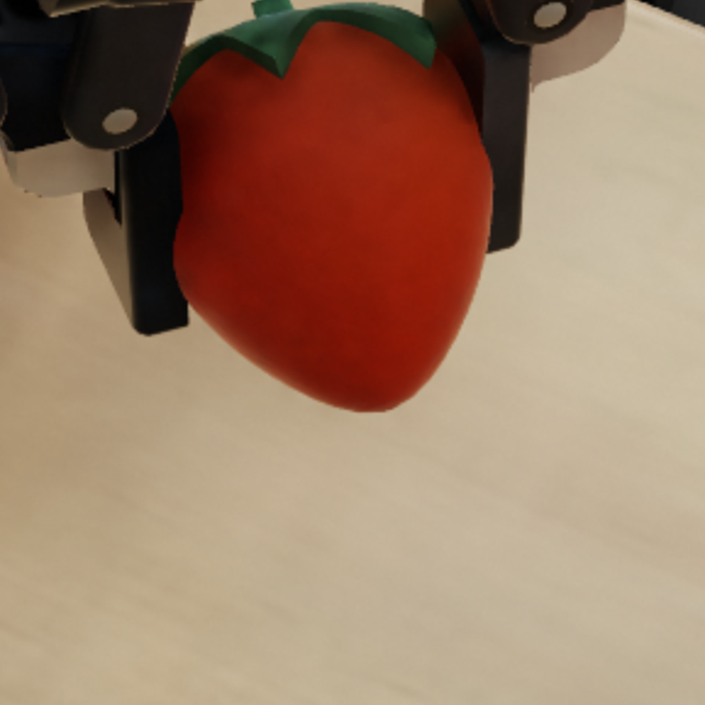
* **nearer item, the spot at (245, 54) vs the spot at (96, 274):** The spot at (245, 54).
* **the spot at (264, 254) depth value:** 48 centimetres.
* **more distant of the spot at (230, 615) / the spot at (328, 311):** The spot at (230, 615).
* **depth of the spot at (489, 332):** 65 centimetres.
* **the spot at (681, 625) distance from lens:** 61 centimetres.
